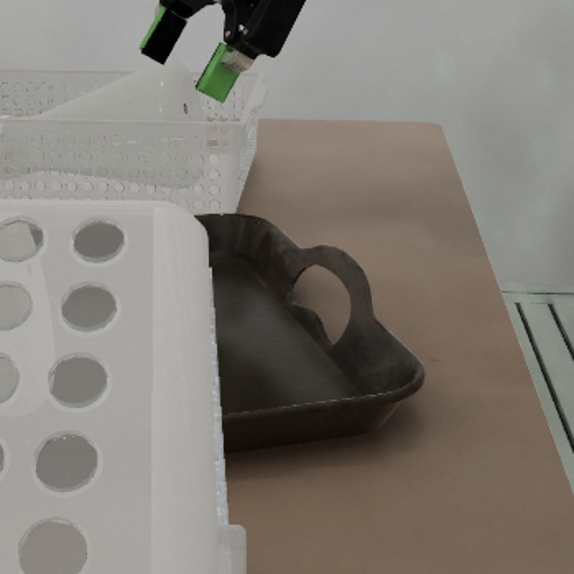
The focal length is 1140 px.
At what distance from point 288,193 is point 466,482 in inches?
17.86

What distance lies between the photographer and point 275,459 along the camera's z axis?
1.702ft

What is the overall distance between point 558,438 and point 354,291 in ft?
0.96

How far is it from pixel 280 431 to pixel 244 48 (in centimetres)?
32.9

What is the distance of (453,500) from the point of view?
0.49m

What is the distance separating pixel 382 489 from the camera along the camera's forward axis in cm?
49.7

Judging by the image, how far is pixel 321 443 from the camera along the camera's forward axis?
0.53 m

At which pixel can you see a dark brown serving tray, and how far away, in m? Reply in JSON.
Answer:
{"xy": [255, 318], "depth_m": 0.658}

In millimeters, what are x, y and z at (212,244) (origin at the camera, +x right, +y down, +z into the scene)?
(-50, -29, 762)

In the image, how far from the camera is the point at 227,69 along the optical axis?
771 mm

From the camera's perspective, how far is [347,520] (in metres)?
0.47

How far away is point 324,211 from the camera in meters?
0.88

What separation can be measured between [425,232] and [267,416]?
1.187ft

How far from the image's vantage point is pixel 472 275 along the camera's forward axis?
2.453 feet

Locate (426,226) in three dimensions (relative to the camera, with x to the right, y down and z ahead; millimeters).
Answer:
(103, -45, 845)
